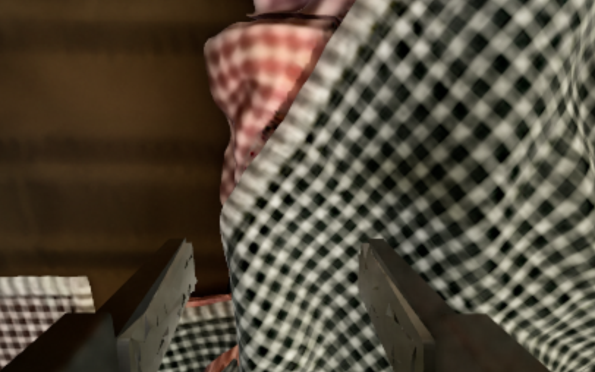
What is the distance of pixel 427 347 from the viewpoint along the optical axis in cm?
5.1

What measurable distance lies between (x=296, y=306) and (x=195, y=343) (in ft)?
0.312

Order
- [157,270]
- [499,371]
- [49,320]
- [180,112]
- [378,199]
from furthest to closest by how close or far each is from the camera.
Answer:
1. [49,320]
2. [180,112]
3. [378,199]
4. [157,270]
5. [499,371]

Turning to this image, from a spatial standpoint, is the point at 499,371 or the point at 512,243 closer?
the point at 499,371

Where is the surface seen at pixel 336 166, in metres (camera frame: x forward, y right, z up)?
(0.135, 0.016, 0.008)

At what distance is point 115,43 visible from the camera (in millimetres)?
150

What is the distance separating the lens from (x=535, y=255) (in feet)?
0.415

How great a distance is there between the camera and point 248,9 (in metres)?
0.150

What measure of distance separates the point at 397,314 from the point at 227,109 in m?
0.109

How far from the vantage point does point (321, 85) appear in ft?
0.397

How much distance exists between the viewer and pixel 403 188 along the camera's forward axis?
0.131 meters

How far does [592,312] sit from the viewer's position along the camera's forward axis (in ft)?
0.472

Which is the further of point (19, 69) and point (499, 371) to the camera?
point (19, 69)

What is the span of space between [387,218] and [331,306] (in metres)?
0.055

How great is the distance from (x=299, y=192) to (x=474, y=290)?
80 millimetres

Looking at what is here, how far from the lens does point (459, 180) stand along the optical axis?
11.7 centimetres

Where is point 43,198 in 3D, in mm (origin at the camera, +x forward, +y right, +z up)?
(171, -145, -7)

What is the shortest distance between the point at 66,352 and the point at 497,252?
0.134m

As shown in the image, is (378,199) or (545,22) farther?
(378,199)

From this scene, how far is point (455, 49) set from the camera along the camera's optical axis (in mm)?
112

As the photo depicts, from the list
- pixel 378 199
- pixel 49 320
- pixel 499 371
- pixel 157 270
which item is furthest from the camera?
pixel 49 320

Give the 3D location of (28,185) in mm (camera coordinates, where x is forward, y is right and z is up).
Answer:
(168, -151, 0)

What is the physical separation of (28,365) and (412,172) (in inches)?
4.77
